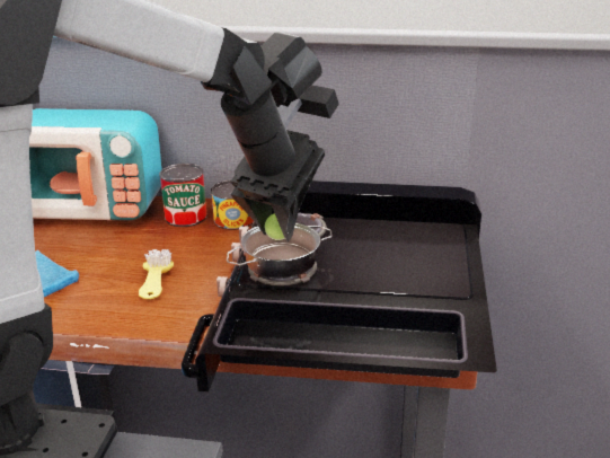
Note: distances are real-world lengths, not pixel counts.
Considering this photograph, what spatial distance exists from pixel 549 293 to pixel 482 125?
334 millimetres

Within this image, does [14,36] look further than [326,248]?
No

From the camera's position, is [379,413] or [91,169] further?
[379,413]

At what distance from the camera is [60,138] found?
1144 millimetres

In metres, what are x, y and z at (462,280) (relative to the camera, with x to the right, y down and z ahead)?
(0.198, 0.064, 0.938)

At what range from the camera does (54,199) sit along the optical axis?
1201 millimetres

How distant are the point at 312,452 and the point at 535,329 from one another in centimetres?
52.2

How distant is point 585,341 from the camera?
132.4 centimetres

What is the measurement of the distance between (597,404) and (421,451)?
21.57 inches

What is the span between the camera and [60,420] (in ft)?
2.52

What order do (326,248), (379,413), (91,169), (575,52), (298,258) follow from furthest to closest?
(379,413)
(91,169)
(575,52)
(326,248)
(298,258)

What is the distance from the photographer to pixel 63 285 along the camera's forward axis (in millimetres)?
1040

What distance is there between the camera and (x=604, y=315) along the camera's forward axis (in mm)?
1294

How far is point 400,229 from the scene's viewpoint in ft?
3.48

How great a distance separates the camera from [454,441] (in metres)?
1.47

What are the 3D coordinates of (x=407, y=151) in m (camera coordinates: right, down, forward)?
(0.164, -0.123, 1.199)

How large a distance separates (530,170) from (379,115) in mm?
256
